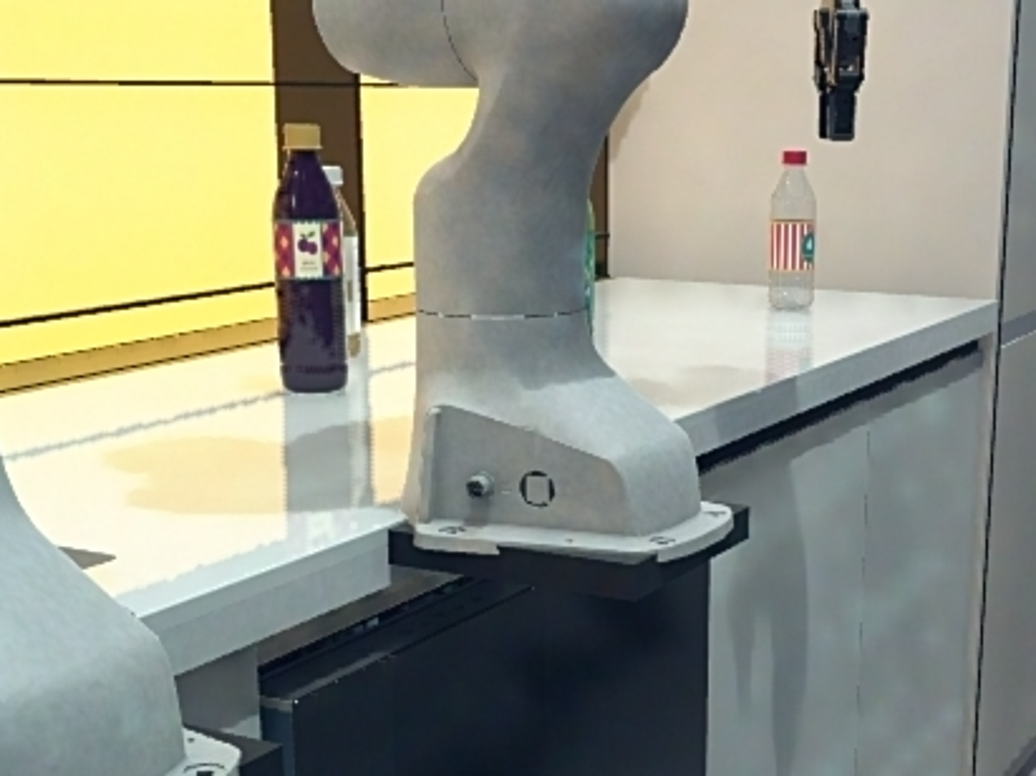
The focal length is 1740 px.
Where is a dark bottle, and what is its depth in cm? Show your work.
Pixel: (306, 361)
Edge pixels: (302, 149), (316, 394)
Apparent size = sqrt((316 - 302)**2 + (394 - 149)**2) = 245 px
True size ~ 21.5 cm
Distance from the camera = focal length * true size / apparent size = 1740 * 21.5 / 245 = 152.7 cm
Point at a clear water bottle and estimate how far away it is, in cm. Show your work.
Pixel: (787, 273)
Edge pixels: (792, 151), (792, 309)
Apparent size = 309 - 151 = 158 px
True size ~ 19.5 cm
Distance from the camera = focal length * true size / apparent size = 1740 * 19.5 / 158 = 214.7 cm
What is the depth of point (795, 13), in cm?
235.5
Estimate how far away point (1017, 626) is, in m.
2.629
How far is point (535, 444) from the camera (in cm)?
107.4
